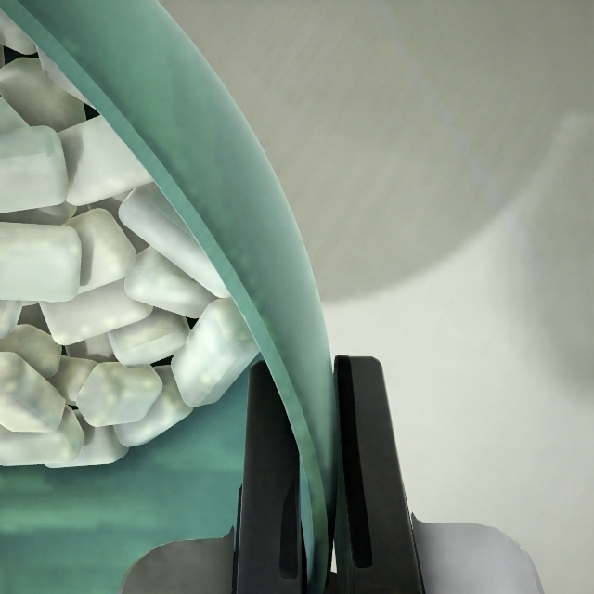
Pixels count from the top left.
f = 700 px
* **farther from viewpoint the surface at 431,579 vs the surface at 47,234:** The surface at 47,234.
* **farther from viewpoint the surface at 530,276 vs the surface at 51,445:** The surface at 530,276.
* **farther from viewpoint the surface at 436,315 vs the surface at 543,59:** The surface at 436,315.
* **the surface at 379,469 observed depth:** 7.9 cm.
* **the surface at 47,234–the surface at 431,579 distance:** 8.2 cm.
